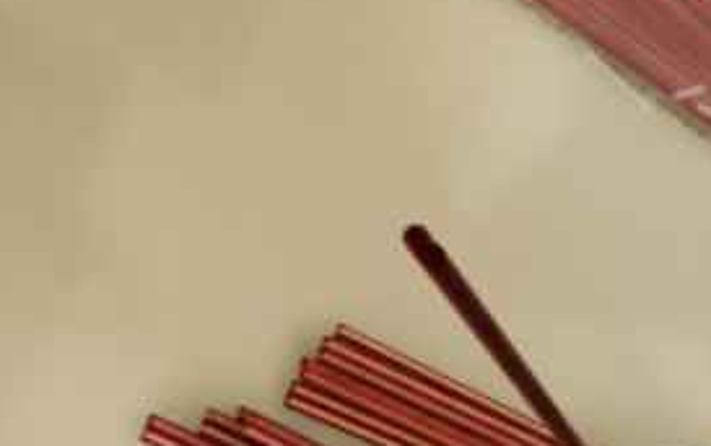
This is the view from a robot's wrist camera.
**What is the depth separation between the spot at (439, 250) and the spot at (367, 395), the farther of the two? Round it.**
19 cm

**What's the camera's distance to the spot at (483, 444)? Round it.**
38 cm

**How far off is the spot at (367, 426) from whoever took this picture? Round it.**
37 cm

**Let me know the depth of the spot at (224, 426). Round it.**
35 cm

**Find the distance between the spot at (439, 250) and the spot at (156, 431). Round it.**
18 cm

